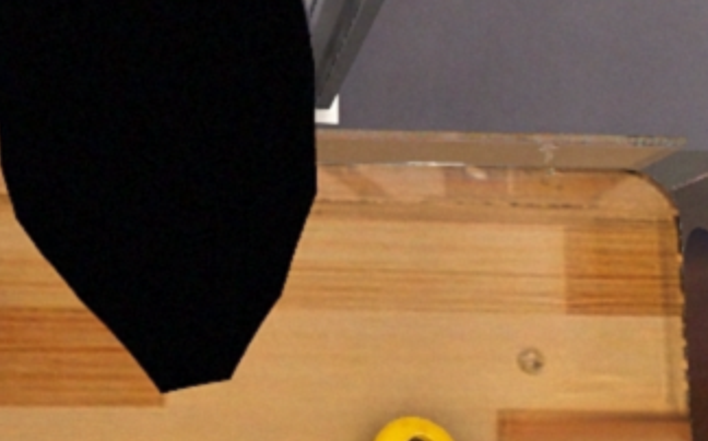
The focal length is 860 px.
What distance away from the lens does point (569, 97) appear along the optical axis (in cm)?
90.8

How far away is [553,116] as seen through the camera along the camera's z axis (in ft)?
2.954

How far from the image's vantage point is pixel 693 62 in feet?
3.089

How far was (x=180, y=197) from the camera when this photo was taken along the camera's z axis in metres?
0.020

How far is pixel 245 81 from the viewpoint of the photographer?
0.81 inches

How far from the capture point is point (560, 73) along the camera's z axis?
0.911 meters

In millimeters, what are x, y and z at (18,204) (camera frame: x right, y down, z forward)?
(-7, 0, 17)

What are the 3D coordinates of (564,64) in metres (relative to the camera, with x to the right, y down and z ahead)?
(0.211, -0.157, 0.914)

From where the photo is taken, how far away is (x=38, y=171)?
0.018 meters

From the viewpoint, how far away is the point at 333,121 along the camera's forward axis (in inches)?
30.13

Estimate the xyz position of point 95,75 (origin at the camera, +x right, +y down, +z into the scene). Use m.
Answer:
(-0.006, -0.004, 0.020)

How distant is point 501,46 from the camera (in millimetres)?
905
